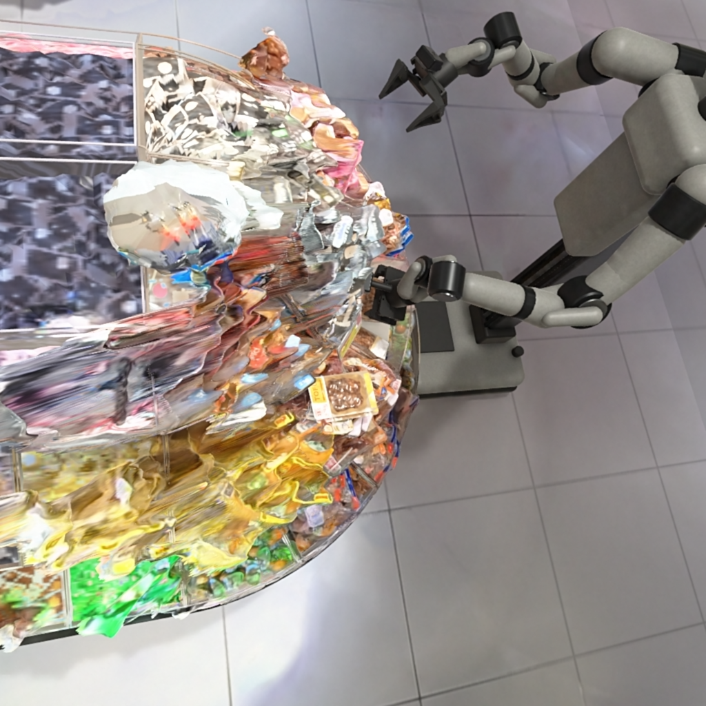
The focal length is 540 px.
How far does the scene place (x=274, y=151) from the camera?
79.8 cm

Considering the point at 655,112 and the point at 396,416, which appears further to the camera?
the point at 396,416

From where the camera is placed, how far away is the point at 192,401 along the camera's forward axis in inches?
29.88

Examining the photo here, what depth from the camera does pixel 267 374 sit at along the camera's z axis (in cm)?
78.5

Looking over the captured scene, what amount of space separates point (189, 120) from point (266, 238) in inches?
10.08

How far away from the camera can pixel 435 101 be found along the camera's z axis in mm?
1075

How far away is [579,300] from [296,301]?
0.538 m

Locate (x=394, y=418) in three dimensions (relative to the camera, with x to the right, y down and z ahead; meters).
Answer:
(0.107, 0.168, 1.397)

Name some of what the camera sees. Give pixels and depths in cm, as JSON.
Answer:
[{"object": "clear bin", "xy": [218, 72], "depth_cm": 86.7}, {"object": "white bag", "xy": [169, 219], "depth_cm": 66.4}]

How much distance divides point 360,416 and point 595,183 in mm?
767

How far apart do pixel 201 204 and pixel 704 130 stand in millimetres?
894

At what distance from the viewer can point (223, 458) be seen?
3.144 feet

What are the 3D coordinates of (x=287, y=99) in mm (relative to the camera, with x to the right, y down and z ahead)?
(-105, -407, 872)

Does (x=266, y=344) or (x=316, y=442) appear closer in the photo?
(x=266, y=344)

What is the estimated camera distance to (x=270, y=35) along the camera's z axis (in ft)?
3.052

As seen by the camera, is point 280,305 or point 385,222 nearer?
point 280,305

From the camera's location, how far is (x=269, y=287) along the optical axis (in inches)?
30.77

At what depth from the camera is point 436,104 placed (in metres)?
1.075
